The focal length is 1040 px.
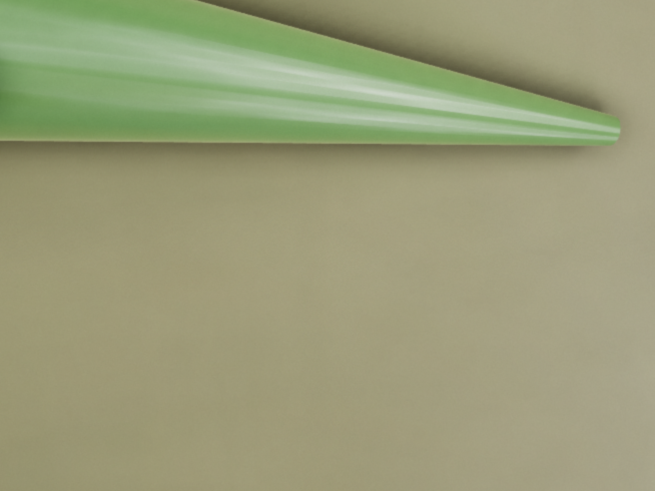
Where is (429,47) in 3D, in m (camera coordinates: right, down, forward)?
(0.012, -0.024, 0.126)

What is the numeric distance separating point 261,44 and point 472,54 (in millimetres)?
31

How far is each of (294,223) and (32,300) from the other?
0.036 m

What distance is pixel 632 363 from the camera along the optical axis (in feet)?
0.503

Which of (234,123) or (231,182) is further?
(231,182)

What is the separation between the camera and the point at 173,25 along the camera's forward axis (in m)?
0.105

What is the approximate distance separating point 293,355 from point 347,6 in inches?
1.94

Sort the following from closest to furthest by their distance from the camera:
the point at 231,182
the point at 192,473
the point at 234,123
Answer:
the point at 234,123 < the point at 231,182 < the point at 192,473

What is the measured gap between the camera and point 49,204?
0.421ft

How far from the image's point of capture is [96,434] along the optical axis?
14.6 cm

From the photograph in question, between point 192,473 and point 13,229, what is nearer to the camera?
point 13,229

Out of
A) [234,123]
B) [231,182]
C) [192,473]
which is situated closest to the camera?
[234,123]

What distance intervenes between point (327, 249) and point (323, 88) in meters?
0.031

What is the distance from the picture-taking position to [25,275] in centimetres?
13.3

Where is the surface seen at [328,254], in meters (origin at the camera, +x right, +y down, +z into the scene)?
(0.000, 0.001, 0.137)

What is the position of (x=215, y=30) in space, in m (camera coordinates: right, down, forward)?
(-0.012, -0.022, 0.107)

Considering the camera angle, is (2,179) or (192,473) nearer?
(2,179)

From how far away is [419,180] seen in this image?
134 mm

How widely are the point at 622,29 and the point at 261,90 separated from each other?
0.049 metres

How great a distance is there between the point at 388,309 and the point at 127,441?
1.65 inches

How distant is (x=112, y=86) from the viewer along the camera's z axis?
0.102 meters

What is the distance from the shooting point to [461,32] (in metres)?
0.126

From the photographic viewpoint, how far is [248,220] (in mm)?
133
